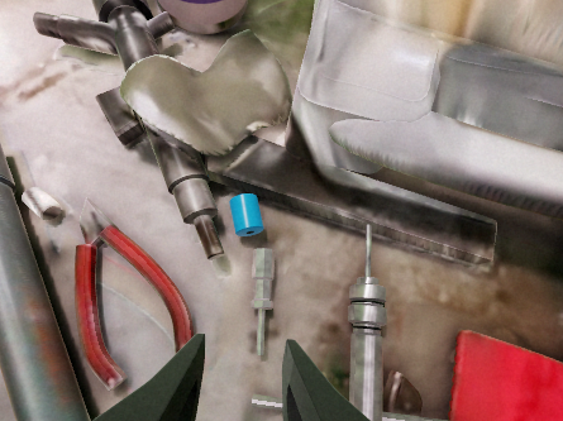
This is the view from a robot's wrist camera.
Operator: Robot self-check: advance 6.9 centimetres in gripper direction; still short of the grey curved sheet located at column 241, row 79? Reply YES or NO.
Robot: YES
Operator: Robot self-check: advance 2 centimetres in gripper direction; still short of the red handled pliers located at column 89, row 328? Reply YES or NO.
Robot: YES
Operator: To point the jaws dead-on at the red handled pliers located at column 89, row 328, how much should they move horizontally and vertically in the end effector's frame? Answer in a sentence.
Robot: You'd move 8.2 centimetres left and 2.4 centimetres down.
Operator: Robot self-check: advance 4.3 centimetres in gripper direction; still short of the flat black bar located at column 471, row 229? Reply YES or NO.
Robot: YES
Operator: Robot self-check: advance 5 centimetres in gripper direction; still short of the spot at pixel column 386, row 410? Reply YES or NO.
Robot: NO
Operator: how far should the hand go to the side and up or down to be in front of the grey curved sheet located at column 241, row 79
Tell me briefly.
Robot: 0.5 centimetres left and 9.3 centimetres up, roughly.
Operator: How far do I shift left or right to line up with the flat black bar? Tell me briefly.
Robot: 13.3 centimetres right, roughly.
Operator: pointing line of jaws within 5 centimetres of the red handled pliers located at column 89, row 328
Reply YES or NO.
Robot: NO
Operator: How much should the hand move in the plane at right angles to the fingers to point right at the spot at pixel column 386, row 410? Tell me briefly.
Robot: Just 7.1 centimetres right and 6.4 centimetres down.
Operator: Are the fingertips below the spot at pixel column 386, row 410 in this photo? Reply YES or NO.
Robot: NO.
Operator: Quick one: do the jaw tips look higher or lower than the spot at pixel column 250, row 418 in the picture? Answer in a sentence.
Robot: The jaw tips are higher in the picture.
